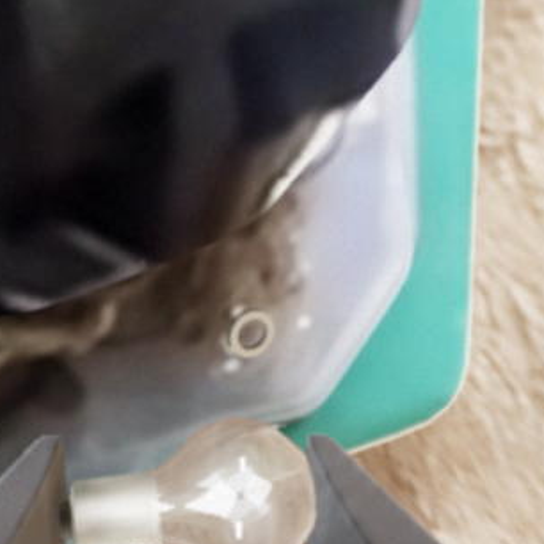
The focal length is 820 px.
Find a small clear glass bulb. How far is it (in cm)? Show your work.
Pixel: (249, 477)
Edge pixels: (93, 478), (314, 509)
Apparent span = √((314 - 93)² + (509 - 478)²) = 223 px
True span ≈ 2.8 cm
Depth = focal length × true span / apparent span = 820 × 2.8 / 223 = 10.3 cm
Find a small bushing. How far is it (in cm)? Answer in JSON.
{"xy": [255, 351], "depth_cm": 14.8}
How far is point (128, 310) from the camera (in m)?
0.135
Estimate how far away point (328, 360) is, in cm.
15.6
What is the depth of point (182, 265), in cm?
13.5
